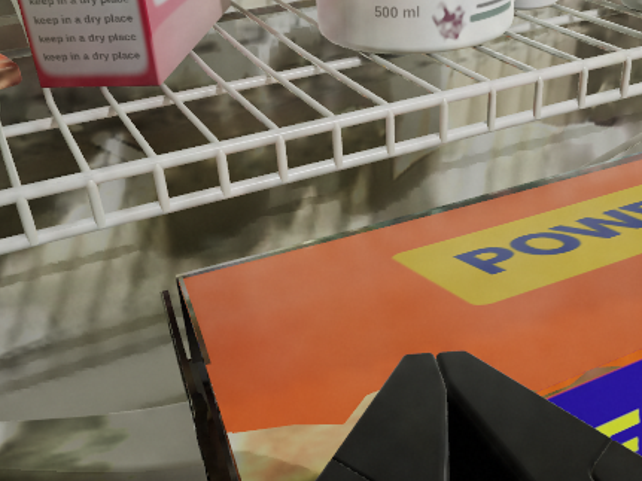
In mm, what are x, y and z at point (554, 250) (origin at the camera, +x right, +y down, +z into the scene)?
(68, 3, 229)

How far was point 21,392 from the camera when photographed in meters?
0.718

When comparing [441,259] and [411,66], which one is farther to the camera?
[411,66]

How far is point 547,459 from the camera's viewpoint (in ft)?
0.228

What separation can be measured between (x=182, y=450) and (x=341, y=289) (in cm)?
23.0

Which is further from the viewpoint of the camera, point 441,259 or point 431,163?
point 431,163

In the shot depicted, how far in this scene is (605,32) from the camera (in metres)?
0.801

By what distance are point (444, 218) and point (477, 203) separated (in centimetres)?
2.1

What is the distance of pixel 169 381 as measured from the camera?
779 mm

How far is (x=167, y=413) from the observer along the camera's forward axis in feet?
1.471

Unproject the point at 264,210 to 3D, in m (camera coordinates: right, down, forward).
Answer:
(-0.052, -0.028, 0.735)

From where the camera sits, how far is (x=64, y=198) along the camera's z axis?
654 mm

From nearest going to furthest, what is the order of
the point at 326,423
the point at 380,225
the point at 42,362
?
the point at 326,423 → the point at 380,225 → the point at 42,362

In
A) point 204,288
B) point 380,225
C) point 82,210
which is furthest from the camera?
point 82,210

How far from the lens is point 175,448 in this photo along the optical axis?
424 millimetres

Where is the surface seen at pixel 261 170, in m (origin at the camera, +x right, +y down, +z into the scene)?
(-0.054, -0.063, 0.715)

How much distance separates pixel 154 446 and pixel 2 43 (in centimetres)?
33.1

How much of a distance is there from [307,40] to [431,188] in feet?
0.693

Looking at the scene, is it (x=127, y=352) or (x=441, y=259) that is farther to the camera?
(x=127, y=352)

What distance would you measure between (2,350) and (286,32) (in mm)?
368

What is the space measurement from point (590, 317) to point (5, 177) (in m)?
0.552

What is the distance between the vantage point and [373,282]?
0.234 metres

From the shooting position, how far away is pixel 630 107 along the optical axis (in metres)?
0.863
